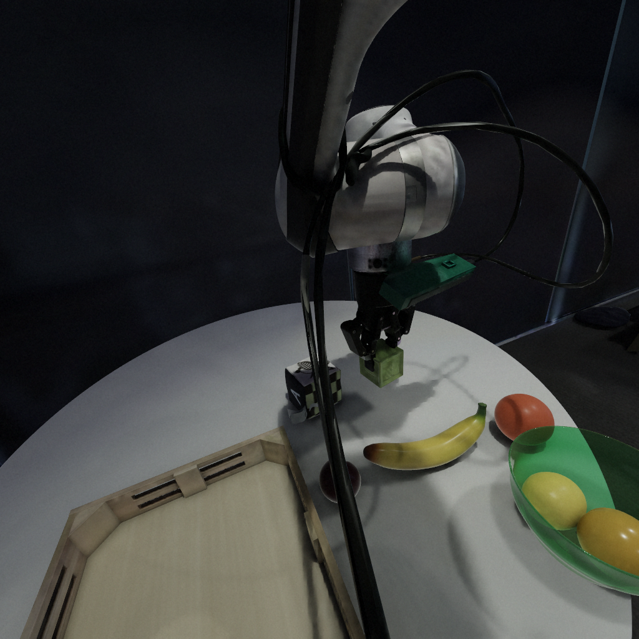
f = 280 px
Along the camera's viewing axis, the spot at (268, 497) is 0.388 m out.
The 3D distance between the spot at (163, 144) and the yellow banana at pixel (385, 455) comes to 1.044 m.
The camera's distance to the spot at (207, 555) comes out to 0.334 m.
The z-distance from the camera to the green cube at pixel (392, 359) is 0.464 m.
From the look of it, the yellow banana at pixel (385, 455) is 0.379 m from the camera.
Looking at the spot at (532, 195) and the spot at (62, 189), the camera sits closer to the spot at (62, 189).
